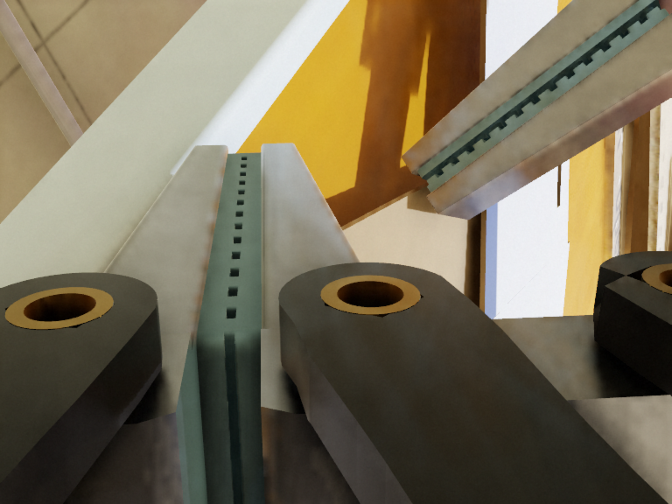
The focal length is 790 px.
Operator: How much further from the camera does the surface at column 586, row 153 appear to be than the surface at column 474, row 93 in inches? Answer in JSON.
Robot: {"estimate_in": 9.7}
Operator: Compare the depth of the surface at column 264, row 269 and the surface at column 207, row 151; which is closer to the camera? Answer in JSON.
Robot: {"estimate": "surface at column 264, row 269"}
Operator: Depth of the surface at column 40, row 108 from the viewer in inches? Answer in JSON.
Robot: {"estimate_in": 38.4}
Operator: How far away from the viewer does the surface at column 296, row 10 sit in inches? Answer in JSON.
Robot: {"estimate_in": 6.0}
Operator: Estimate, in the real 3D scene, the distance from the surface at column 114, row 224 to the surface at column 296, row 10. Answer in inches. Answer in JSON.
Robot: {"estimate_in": 2.3}
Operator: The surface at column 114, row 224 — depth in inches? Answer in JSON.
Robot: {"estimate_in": 4.7}
